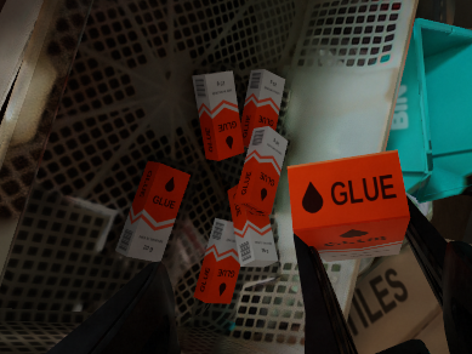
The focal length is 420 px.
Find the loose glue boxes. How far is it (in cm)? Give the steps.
Position in the image: (217, 84)
Edges: (212, 72), (226, 158)
Apparent span = sqrt((226 - 212)^2 + (158 - 72)^2) = 87 px
Physical span ≈ 9.3 cm
Distance from the camera = focal length * physical span / apparent span = 420 * 9.3 / 87 = 44.9 cm
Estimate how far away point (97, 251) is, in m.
0.39
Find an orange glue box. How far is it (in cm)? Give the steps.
Position in the image: (377, 218)
Edges: (291, 217), (407, 200)
Apparent span = sqrt((407 - 291)^2 + (217 - 200)^2) = 117 px
Physical span ≈ 3.8 cm
Distance from the camera = focal length * physical span / apparent span = 420 * 3.8 / 117 = 13.6 cm
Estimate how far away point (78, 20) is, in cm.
20.8
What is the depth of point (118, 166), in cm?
39.7
